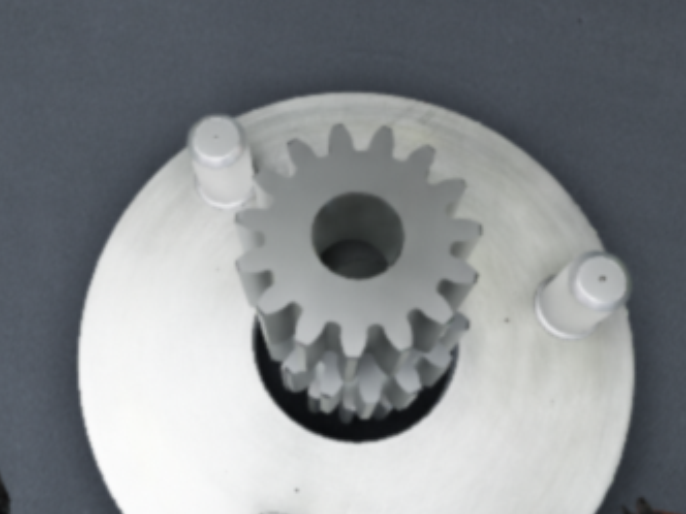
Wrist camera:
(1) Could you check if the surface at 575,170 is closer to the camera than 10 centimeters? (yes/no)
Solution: no
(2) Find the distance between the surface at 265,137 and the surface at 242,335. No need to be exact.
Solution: approximately 5 centimeters
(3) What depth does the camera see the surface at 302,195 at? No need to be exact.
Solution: approximately 14 centimeters
